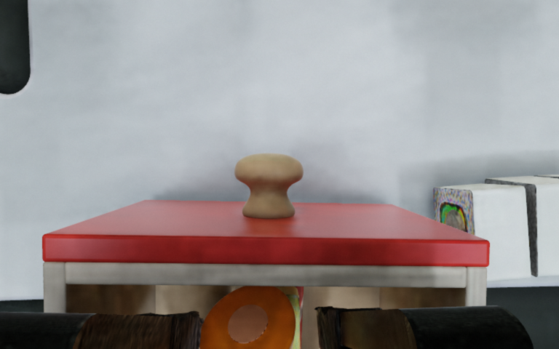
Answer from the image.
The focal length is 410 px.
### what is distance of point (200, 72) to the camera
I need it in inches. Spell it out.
seven inches

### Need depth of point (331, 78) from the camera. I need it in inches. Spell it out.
eight inches

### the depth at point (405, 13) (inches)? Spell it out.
eight inches

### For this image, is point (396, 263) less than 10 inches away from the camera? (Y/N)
Y

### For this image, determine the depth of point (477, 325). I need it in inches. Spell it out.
three inches

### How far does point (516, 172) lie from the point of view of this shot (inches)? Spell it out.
eight inches

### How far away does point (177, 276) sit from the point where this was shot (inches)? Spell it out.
four inches

